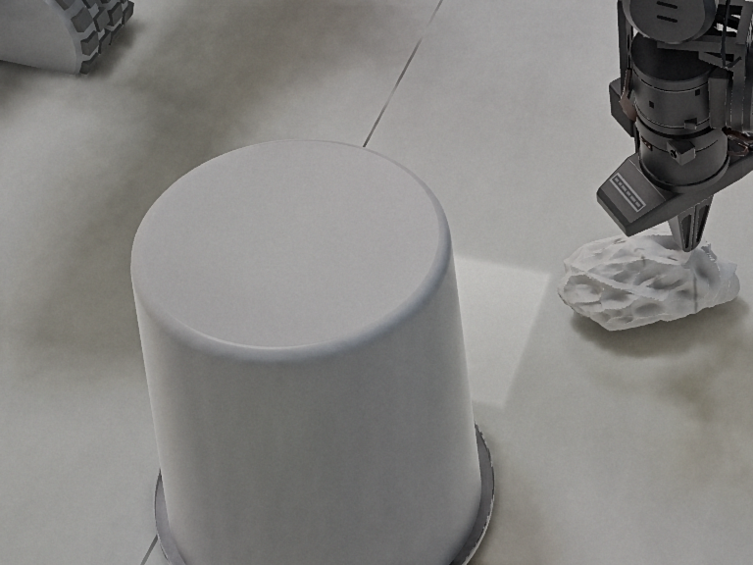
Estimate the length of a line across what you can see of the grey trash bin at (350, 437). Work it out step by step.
True span ≈ 18.7 cm
Edges: (146, 373), (464, 343)
Apparent span = √((464 - 146)² + (373 - 343)²) = 319 px
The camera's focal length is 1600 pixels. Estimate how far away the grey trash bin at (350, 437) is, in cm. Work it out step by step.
Distance from the camera = focal length × true span / apparent span = 1600 × 18.7 / 319 = 93.8 cm
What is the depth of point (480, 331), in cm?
120.1
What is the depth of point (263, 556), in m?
0.978
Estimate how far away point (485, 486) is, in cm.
109.3
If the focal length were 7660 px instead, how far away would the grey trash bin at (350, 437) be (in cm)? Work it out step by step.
Distance from the camera = focal length × true span / apparent span = 7660 × 18.7 / 319 = 449.0 cm
